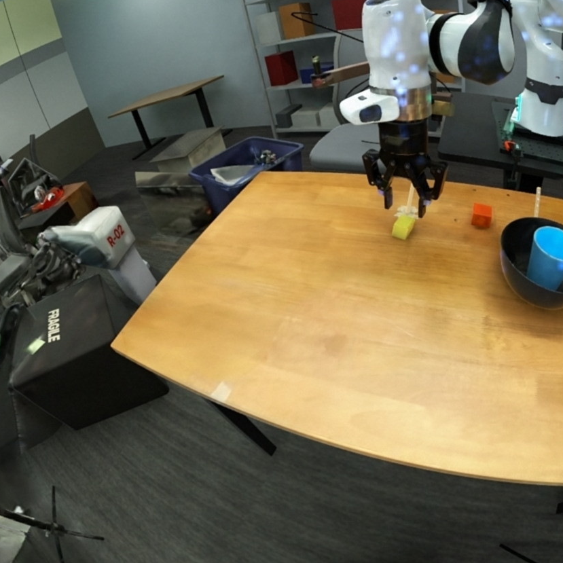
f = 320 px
**Question:** Say whether point (50, 409) is located less than 70 inches from the camera that shot this. Return JSON.
**Answer:** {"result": true}

**Question:** Say whether the blue cup at (551, 269) is located less than 30 inches from the camera that shot this. Return JSON.
**Answer:** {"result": true}

**Question:** Say whether point (26, 459) is located less than 20 inches from the camera that shot this. Return JSON.
**Answer:** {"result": false}

**Question:** Say whether point (493, 356) is located less than 22 inches from the camera that shot this. Return JSON.
**Answer:** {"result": true}

**Question:** Say whether point (432, 62) is located less than 30 inches from the camera that shot this. Return JSON.
**Answer:** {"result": true}

